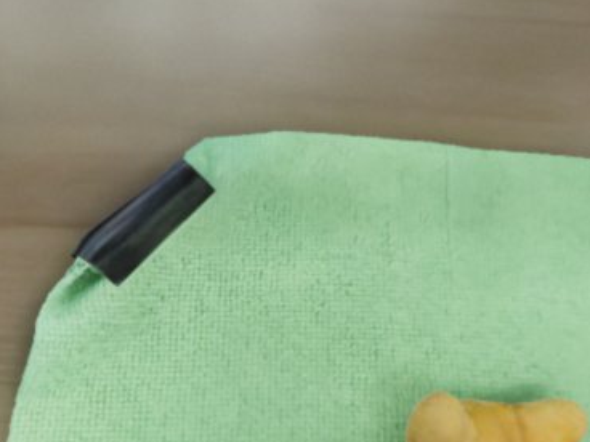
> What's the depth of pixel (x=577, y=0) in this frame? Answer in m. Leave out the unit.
0.276
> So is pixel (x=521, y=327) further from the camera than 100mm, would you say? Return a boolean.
true
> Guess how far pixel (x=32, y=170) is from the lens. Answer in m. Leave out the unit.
0.234
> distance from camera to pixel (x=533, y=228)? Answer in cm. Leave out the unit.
23.5
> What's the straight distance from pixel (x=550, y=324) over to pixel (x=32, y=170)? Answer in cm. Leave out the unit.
19.7
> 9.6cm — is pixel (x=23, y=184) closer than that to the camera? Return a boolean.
false
